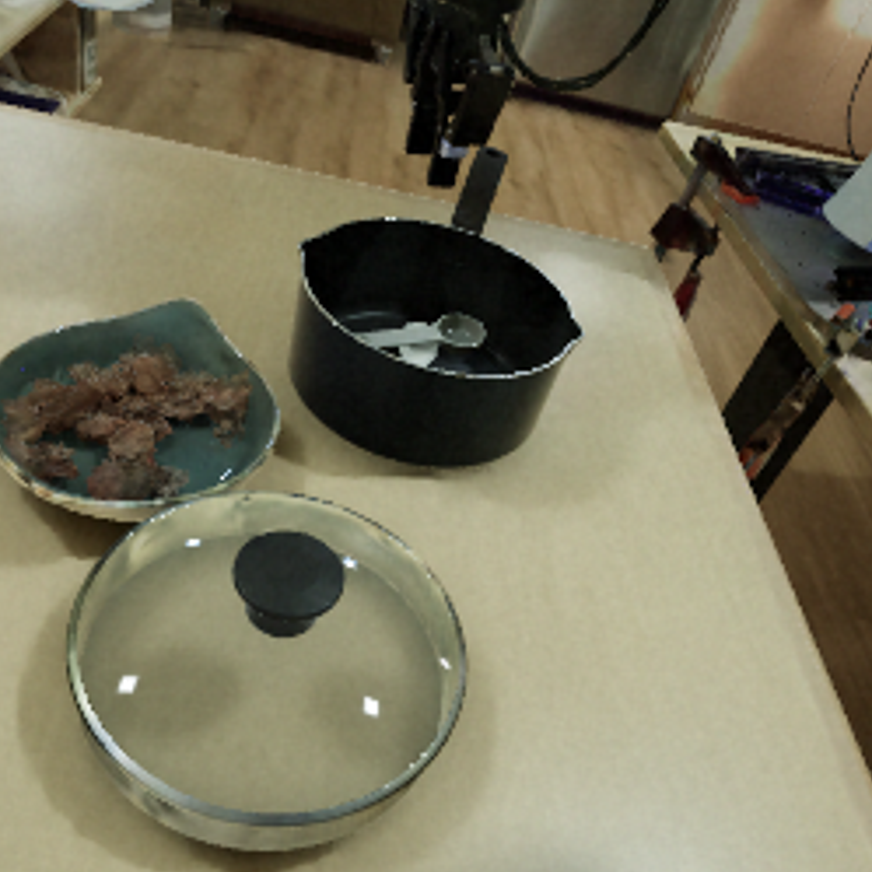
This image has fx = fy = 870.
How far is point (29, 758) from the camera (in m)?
0.41
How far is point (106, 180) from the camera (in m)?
0.82
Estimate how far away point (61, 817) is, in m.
0.39
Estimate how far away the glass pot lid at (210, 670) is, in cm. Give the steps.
Real size ≈ 19.6 cm
Edges: (66, 670), (464, 670)
Size in the image = 464 - 66 = 398 px
Depth = focal length × real size / size in the image = 870 × 19.6 / 398 = 42.8 cm
